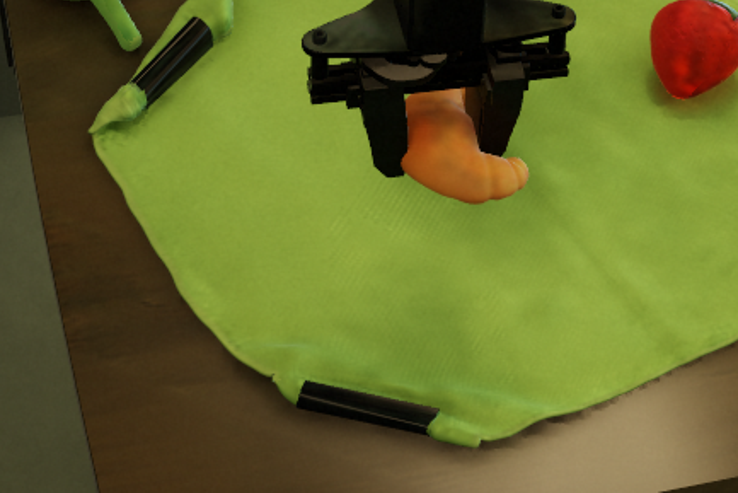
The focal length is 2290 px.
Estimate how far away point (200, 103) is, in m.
0.981
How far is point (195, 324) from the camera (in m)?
0.896
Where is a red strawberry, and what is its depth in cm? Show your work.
Position in the image: (694, 46)
Opposite edges: (678, 0), (719, 83)
Size in the image = √((719 − 678)² + (83 − 0)²) = 93 px
Actual size ≈ 4.1 cm
Distance from the camera = focal length × actual size / size in the image = 2290 × 4.1 / 93 = 101.0 cm
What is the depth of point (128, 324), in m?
0.894
